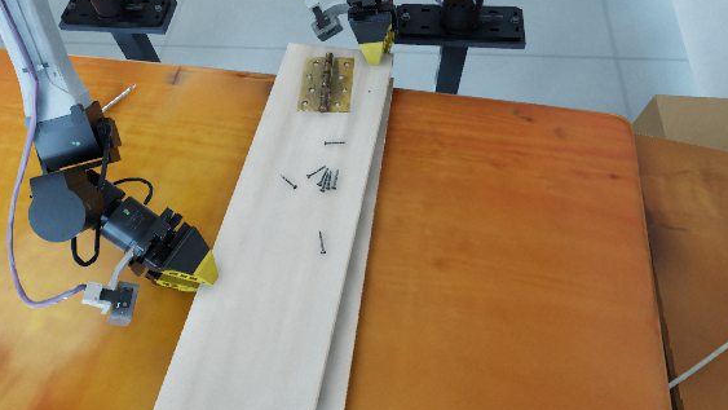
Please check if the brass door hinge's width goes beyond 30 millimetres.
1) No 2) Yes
2
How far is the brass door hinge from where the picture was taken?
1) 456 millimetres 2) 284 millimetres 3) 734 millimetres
3
